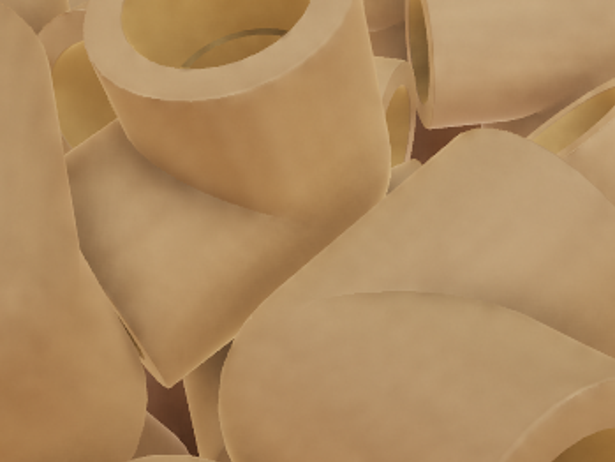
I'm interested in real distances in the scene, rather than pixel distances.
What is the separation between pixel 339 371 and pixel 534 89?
0.114 m

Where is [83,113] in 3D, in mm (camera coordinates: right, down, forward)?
(-37, -20, 176)

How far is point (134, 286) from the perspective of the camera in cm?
12.6

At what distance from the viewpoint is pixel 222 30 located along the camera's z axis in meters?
0.143

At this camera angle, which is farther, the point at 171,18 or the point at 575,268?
the point at 171,18

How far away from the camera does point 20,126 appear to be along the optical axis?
10.7 centimetres

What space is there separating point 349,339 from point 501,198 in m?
0.024

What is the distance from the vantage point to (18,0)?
0.528 ft

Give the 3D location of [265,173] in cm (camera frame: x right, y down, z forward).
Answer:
(-0.5, -0.7, 12.5)

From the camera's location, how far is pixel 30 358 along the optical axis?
0.321 feet

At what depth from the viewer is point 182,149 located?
122 mm

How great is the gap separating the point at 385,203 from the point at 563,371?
34 millimetres

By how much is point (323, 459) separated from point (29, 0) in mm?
95

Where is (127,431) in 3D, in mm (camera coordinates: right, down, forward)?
(-21, 23, 124)

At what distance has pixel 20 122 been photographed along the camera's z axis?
0.107m

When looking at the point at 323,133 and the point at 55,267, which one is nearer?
the point at 55,267

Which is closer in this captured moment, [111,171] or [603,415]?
[603,415]

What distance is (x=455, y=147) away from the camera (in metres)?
0.125

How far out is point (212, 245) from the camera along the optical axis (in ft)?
0.422

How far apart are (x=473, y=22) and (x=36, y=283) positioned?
0.122m

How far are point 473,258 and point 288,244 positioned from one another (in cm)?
3.0
